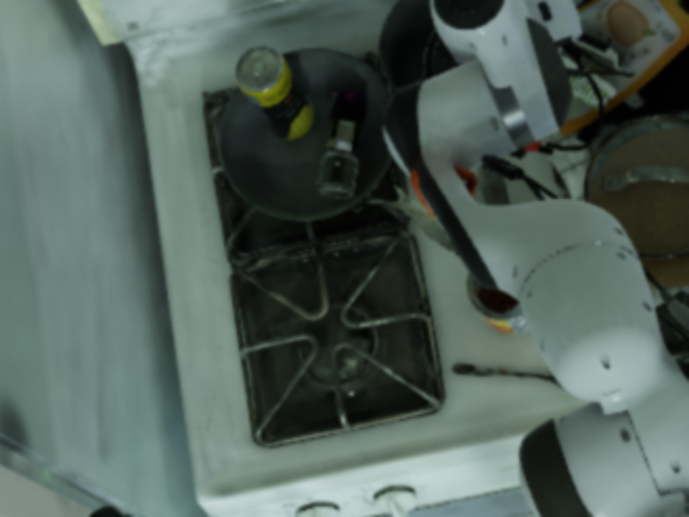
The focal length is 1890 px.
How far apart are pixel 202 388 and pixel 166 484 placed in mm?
117

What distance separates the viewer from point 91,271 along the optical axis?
200.7cm

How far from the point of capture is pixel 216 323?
2173 mm

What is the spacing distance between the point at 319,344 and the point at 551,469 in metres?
0.60

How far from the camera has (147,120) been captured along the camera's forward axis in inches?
88.62

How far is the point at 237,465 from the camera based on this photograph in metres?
2.12

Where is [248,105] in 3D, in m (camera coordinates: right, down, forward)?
(-0.110, -0.175, 2.180)

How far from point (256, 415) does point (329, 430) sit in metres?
0.09

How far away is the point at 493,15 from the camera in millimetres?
1754

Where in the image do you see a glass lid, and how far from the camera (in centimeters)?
(677, 216), 202.6 centimeters

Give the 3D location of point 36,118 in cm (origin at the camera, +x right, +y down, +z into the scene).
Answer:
(-31.3, -14.3, 193.9)

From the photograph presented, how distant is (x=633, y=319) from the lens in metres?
1.56

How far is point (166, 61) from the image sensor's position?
227.0 cm

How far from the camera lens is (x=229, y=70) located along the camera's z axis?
7.419ft
